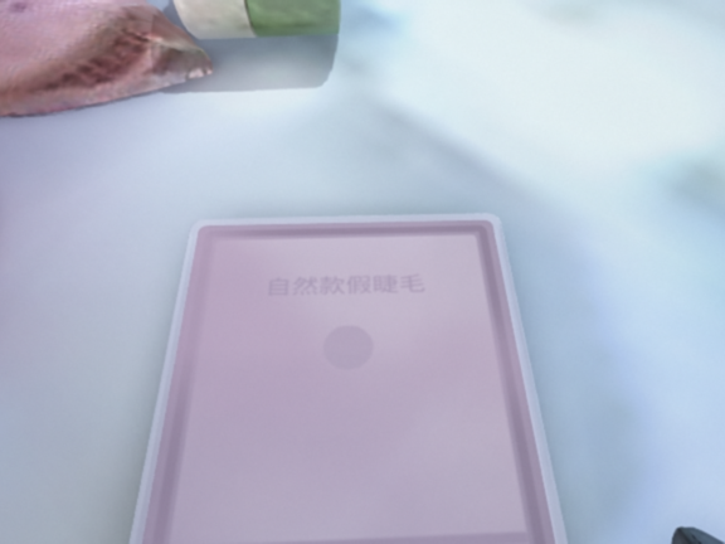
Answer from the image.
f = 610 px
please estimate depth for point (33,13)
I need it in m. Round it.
0.20 m
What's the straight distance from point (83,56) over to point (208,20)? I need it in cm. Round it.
4 cm
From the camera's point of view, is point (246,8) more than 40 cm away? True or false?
false
